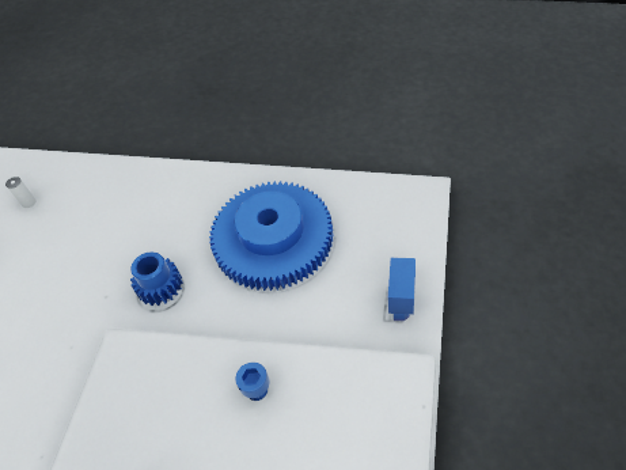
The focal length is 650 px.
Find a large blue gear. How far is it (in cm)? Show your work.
Position in the image: (279, 222)
Edges: (217, 263), (326, 208)
Span in pixels = √((326 − 217)² + (263 − 208)²) = 122 px
Physical span ≈ 6.1 cm
Depth = focal length × physical span ÷ span in pixels = 650 × 6.1 ÷ 122 = 32.5 cm
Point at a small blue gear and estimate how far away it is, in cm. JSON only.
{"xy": [156, 287], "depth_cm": 31.0}
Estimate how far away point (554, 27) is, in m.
0.456
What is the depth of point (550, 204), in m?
0.362
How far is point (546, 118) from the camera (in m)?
0.402
